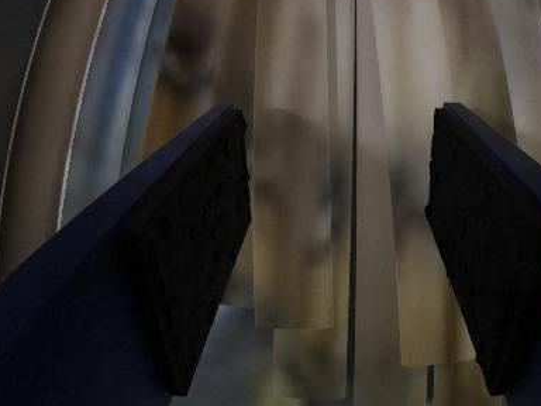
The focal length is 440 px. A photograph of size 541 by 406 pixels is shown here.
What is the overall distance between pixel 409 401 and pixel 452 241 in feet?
0.170

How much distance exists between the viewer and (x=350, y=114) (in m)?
0.106

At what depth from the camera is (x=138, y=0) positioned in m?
0.107

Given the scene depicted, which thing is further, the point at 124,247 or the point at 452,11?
the point at 452,11

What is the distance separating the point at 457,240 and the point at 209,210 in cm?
3.9

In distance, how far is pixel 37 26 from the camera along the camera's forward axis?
0.436ft

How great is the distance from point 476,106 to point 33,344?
3.82 inches

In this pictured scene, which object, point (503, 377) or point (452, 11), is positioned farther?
point (452, 11)

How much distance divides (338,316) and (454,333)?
0.027 m

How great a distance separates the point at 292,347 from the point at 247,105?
6.1 centimetres

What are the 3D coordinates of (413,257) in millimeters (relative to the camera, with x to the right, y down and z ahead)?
(31, 12, 93)

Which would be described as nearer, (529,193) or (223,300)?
(529,193)

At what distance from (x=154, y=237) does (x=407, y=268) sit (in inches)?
2.54

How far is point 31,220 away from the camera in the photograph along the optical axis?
0.063m

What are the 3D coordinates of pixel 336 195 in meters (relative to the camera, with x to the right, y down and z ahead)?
(0.016, -0.002, 0.104)

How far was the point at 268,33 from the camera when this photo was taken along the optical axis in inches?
4.06

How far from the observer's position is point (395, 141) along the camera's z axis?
96mm

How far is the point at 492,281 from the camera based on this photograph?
0.048 metres

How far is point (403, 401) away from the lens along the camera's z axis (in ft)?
0.319

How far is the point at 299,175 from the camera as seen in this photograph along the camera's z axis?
0.324 feet

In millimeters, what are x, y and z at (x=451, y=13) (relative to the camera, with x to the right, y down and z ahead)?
(44, -46, 95)
